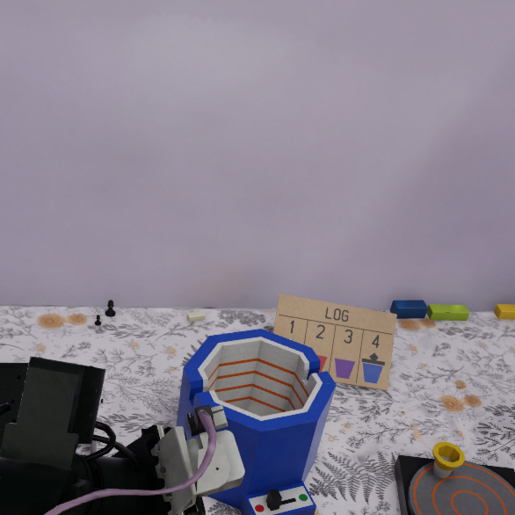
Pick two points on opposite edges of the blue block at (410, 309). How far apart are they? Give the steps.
True span ≈ 6.7 cm
Edge pixels: (390, 309), (426, 309)
Apparent span = 426 − 390 = 36 px
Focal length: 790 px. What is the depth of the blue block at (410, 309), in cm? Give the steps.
Depth = focal length × true span ÷ apparent span = 790 × 6.7 ÷ 36 = 147.0 cm
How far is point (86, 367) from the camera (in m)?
0.58
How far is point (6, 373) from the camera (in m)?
1.05
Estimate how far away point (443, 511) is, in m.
1.04
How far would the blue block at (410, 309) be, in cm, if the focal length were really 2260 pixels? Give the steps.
Depth = focal length × true span ÷ apparent span = 2260 × 6.7 ÷ 36 = 420.6 cm
